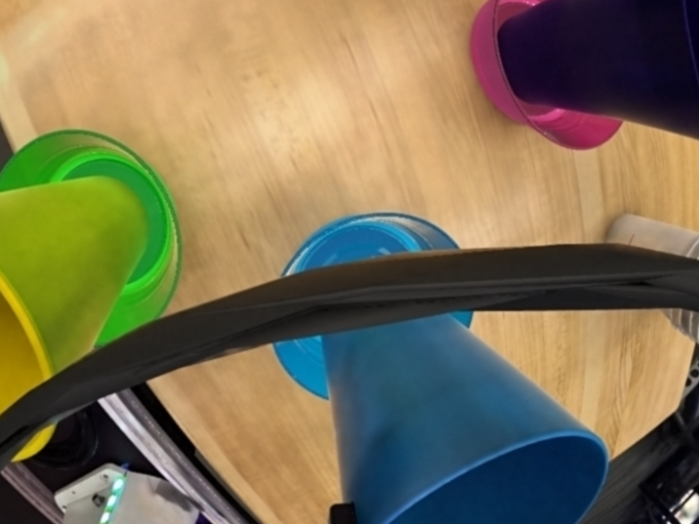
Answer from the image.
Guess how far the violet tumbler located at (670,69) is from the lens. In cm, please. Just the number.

10.2

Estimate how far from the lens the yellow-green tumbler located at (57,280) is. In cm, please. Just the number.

9.3

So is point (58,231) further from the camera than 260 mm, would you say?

no

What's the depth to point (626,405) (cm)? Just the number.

39.7

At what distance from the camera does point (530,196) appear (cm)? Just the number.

26.8

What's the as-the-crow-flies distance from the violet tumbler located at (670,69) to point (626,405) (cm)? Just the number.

44.9

